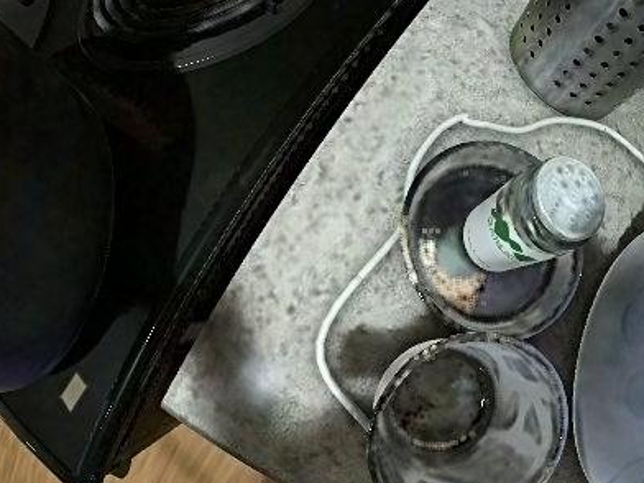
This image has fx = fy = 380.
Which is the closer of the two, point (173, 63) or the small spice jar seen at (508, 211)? the small spice jar seen at (508, 211)
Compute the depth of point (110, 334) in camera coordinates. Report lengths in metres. 0.218 metres
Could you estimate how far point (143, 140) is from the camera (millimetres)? 239 millimetres
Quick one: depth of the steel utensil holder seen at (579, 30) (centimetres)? 18.8 centimetres
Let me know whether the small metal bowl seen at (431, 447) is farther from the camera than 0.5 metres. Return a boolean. false
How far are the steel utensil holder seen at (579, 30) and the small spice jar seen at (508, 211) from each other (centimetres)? 15.1 centimetres
